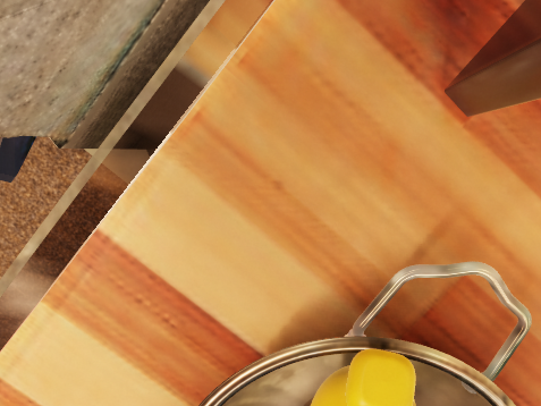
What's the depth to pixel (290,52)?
11.6 cm
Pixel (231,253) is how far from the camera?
12.7 cm
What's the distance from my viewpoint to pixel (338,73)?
11.5 cm
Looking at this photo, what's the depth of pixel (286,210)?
12.3 cm
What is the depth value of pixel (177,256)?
13.0 cm
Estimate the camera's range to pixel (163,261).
13.1 cm
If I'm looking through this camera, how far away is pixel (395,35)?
11.1 cm
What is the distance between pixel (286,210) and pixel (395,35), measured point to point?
5.4 cm
